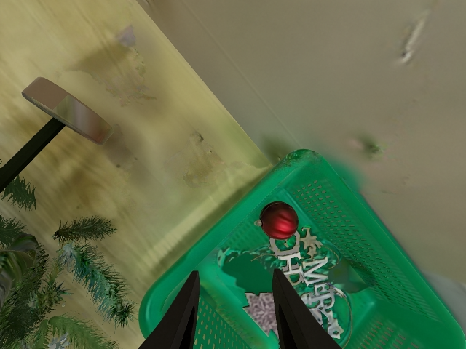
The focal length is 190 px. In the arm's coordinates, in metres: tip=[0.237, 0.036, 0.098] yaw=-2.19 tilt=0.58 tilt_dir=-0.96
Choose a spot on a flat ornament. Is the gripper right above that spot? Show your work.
Flat ornament: at (311, 240)
Spot straight below the gripper: (215, 236)
Gap right in the picture ≈ 0.167 m
Gap up in the picture ≈ -0.036 m
Picture right, in the arm's axes = (cos(yaw), sin(yaw)) = (cos(-2.19), sin(-2.19)) = (-0.580, -0.814)
Picture up, in the arm's axes = (-sin(yaw), cos(yaw)) = (0.814, -0.580)
Move = gap right × picture right + gap up × picture up = 0.167 × (-0.580, -0.814) + (-0.036) × (0.814, -0.580) = (-0.126, -0.115) m
New position = tip + move = (0.237, 0.036) + (-0.126, -0.115) = (0.111, -0.079) m
Length of the move = √((-0.126)² + (-0.115)²) = 0.171 m
Lined up (within 0.02 m)? 0.171 ≥ 0.02, so no
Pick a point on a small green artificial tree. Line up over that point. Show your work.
Small green artificial tree: at (20, 252)
Spot straight below the gripper: (215, 236)
Gap right in the picture ≈ -0.187 m
Gap up in the picture ≈ -0.014 m
Picture right, in the arm's axes = (cos(yaw), sin(yaw)) = (cos(-2.19), sin(-2.19)) = (-0.580, -0.814)
Picture up, in the arm's axes = (-sin(yaw), cos(yaw)) = (0.814, -0.580)
Move = gap right × picture right + gap up × picture up = -0.187 × (-0.580, -0.814) + (-0.014) × (0.814, -0.580) = (0.097, 0.160) m
New position = tip + move = (0.237, 0.036) + (0.097, 0.160) = (0.334, 0.196) m
Length of the move = √(0.097² + 0.160²) = 0.187 m
Lined up to begin with (within 0.02 m)? 0.187 ≥ 0.02, so no
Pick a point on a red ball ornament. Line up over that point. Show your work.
Red ball ornament: at (276, 227)
Spot straight below the gripper: (215, 236)
Gap right in the picture ≈ 0.084 m
Gap up in the picture ≈ -0.003 m
Picture right, in the arm's axes = (cos(yaw), sin(yaw)) = (cos(-2.19), sin(-2.19)) = (-0.580, -0.814)
Picture up, in the arm's axes = (-sin(yaw), cos(yaw)) = (0.814, -0.580)
Move = gap right × picture right + gap up × picture up = 0.084 × (-0.580, -0.814) + (-0.003) × (0.814, -0.580) = (-0.051, -0.067) m
New position = tip + move = (0.237, 0.036) + (-0.051, -0.067) = (0.186, -0.031) m
Length of the move = √((-0.051)² + (-0.067)²) = 0.084 m
Lined up to begin with (within 0.02 m)? 0.084 ≥ 0.02, so no
